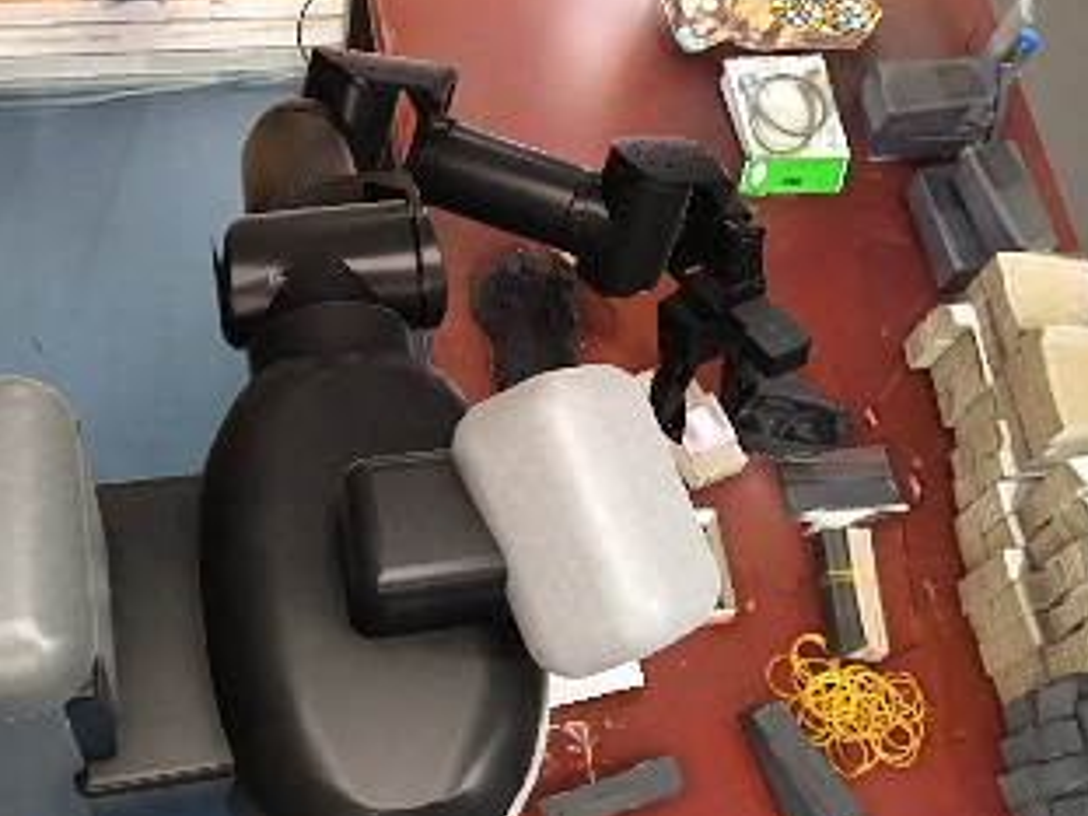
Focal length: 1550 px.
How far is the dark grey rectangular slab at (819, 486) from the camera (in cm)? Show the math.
Actual size ≈ 12.1 cm
Edges: (780, 494), (891, 473)
Size in pixels = √((891 − 780)² + (494 − 473)²) = 113 px
Distance from the camera = focal length × actual size ÷ size in pixels = 1550 × 12.1 ÷ 113 = 166.0 cm
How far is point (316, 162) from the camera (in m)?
1.082
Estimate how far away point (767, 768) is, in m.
1.460
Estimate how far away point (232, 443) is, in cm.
88.8
